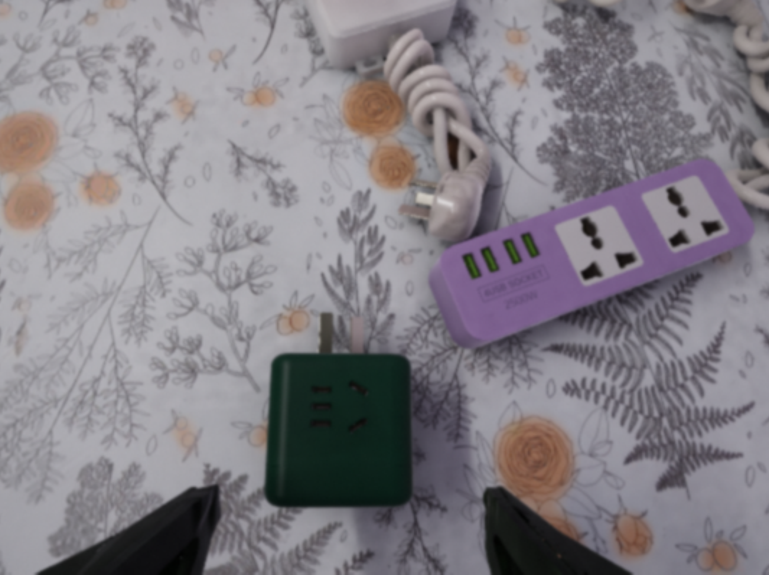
Measured from the fingertips in the gripper frame, the purple power strip seen at (688, 224) lies 16.8 cm to the right, 7.2 cm up and 10.9 cm forward.
Getting the TCP in line with the dark green plug adapter takes 0.5 cm to the right and 0.6 cm up.
The forward distance from the fingertips along the gripper's pointing direction to the dark green plug adapter is 3.4 cm.
